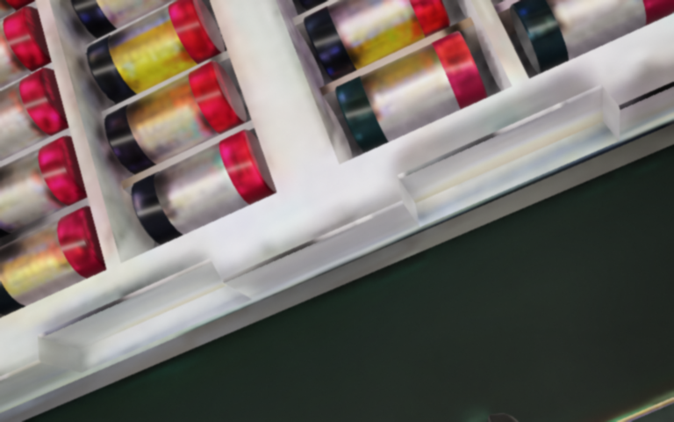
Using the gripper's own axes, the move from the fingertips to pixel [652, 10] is 7.1 cm right, 4.4 cm up and 9.9 cm forward.
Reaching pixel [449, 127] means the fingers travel 2.3 cm right, 1.9 cm up and 8.7 cm forward.
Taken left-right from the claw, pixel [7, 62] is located 9.8 cm left.
